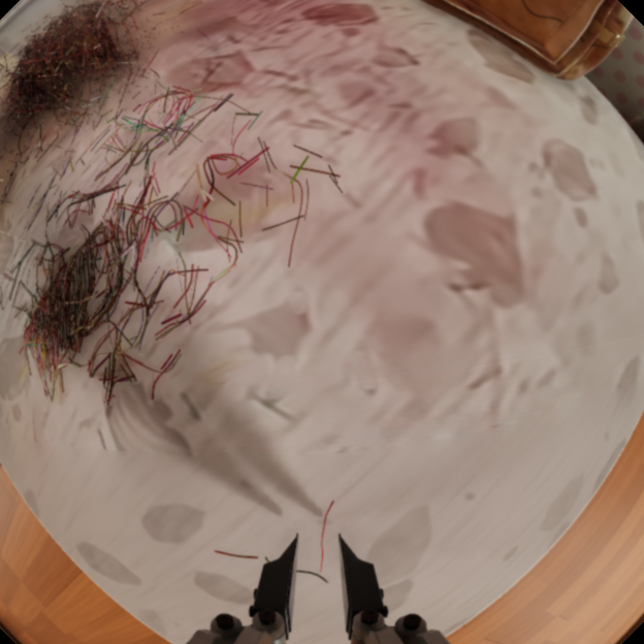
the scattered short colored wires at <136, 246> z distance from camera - 0.142 m
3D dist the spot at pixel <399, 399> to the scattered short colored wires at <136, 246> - 0.161 m
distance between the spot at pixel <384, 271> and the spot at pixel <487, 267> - 0.059 m
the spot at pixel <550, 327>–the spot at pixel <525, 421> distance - 0.056 m
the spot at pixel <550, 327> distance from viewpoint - 0.143 m
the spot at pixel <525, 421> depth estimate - 0.140 m
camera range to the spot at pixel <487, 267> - 0.144 m
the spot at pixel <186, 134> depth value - 0.148 m
